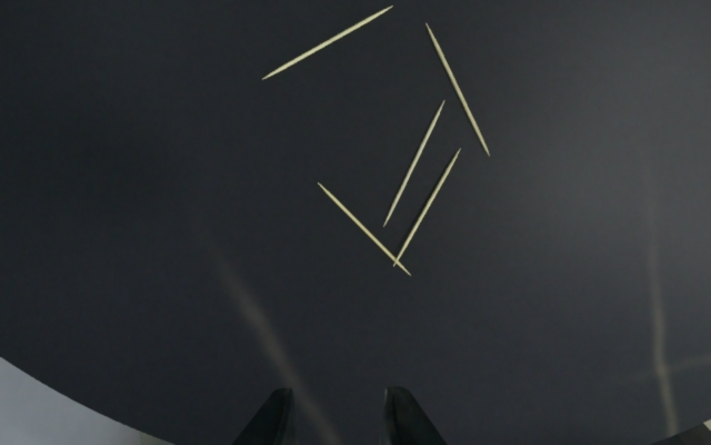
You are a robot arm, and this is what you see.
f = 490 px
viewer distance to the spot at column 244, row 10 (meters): 0.200
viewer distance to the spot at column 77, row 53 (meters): 0.208
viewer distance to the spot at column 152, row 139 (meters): 0.218
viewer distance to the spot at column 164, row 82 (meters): 0.210
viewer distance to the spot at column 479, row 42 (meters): 0.201
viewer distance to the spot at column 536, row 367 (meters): 0.245
